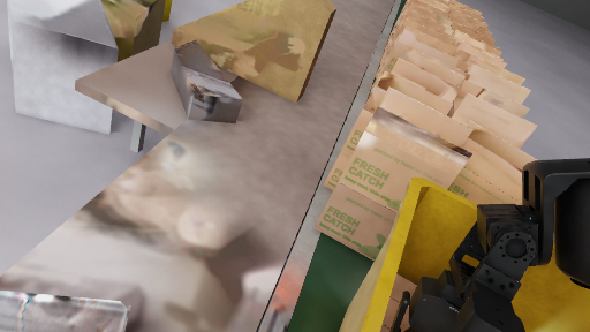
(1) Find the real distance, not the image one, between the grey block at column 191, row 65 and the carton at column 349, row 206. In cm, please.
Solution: approximately 65.9 cm
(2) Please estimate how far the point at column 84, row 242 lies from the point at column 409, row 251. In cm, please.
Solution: approximately 55.3 cm
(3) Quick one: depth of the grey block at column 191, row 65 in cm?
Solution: approximately 121.2 cm
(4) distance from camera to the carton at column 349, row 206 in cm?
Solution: approximately 84.5 cm
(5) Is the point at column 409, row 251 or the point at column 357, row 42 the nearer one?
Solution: the point at column 409, row 251
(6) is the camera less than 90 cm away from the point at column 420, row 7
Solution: no
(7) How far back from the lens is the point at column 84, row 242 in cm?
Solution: approximately 73.8 cm
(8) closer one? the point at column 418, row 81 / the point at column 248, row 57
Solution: the point at column 418, row 81
